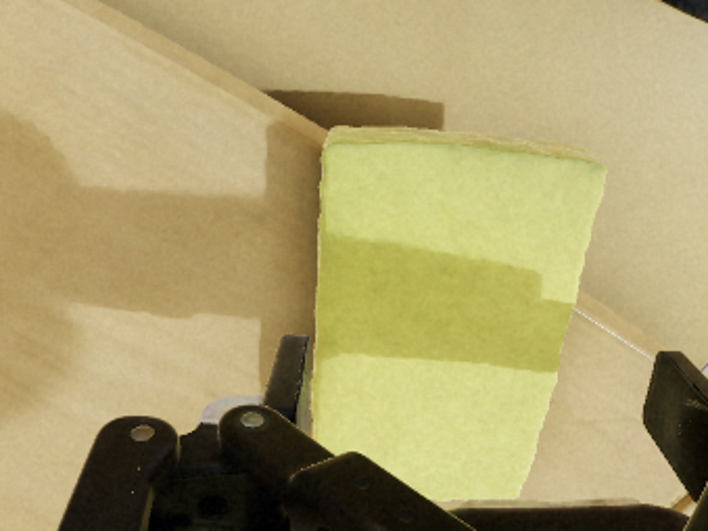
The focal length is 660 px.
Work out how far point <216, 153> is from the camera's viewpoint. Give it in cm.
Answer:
17.4cm
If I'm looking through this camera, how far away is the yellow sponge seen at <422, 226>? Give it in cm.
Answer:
16.2cm
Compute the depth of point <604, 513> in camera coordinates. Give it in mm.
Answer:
91mm
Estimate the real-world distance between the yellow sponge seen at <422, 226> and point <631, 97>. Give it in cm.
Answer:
9.7cm
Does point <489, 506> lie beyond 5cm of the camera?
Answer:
yes
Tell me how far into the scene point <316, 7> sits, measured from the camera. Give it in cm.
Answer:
19.1cm
